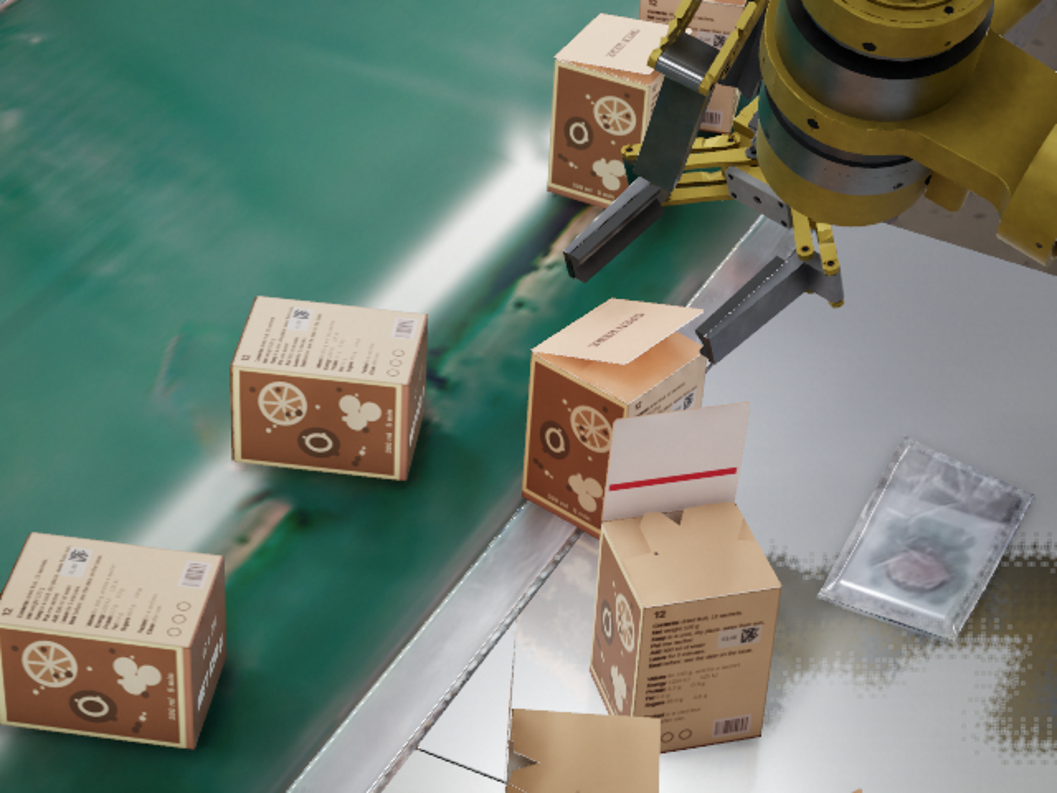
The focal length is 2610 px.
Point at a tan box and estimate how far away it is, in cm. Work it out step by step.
Location: (654, 617)
Edge pixels: (675, 751), (703, 408)
Apparent size = √((703 − 675)² + (751 − 408)²) = 344 px
True size ≈ 18.1 cm
Distance = focal length × true size / apparent size = 2610 × 18.1 / 344 = 137.3 cm
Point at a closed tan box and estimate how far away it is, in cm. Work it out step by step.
Location: (293, 365)
Edge pixels: (318, 470), (336, 304)
Apparent size = √((336 − 318)² + (470 − 304)²) = 167 px
True size ≈ 10.0 cm
Distance = focal length × true size / apparent size = 2610 × 10.0 / 167 = 156.3 cm
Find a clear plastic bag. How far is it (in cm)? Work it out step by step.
Location: (899, 559)
Edge pixels: (862, 511), (990, 578)
Apparent size = √((990 − 862)² + (578 − 511)²) = 144 px
True size ≈ 8.6 cm
Distance = focal length × true size / apparent size = 2610 × 8.6 / 144 = 155.9 cm
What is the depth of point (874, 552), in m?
1.482
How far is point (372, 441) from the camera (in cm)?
150.8
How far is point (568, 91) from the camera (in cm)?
174.0
